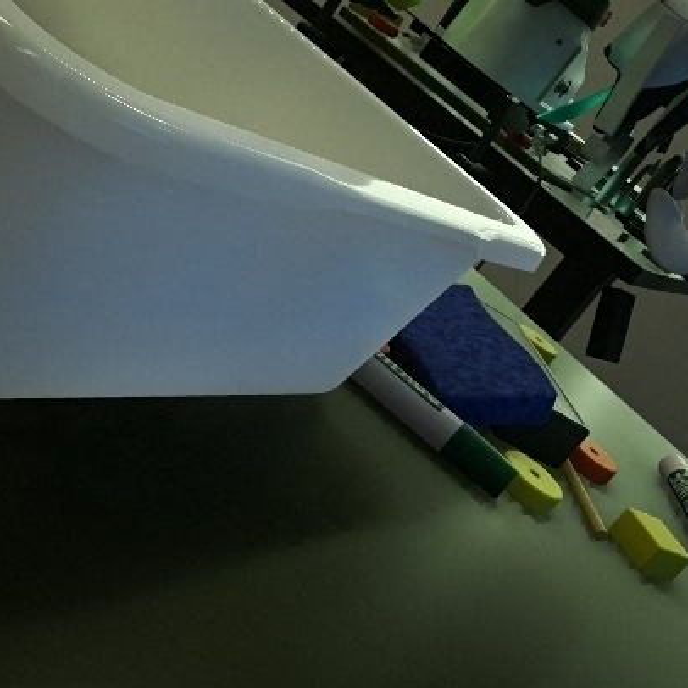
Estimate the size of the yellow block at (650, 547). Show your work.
Physical size ≈ 4.0 cm
Edges: (622, 513), (675, 577)
Size in the image = √((675 - 622)² + (577 - 513)²) = 83 px
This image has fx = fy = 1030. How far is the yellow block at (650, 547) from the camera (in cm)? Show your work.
Distance = focal length × physical size / size in the image = 1030 × 4.0 / 83 = 49.6 cm
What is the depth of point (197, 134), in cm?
21.0
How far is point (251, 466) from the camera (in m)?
0.343
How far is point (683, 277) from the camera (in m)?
1.136
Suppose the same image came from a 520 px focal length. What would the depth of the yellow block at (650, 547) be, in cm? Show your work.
Distance = focal length × physical size / size in the image = 520 × 4.0 / 83 = 25.1 cm
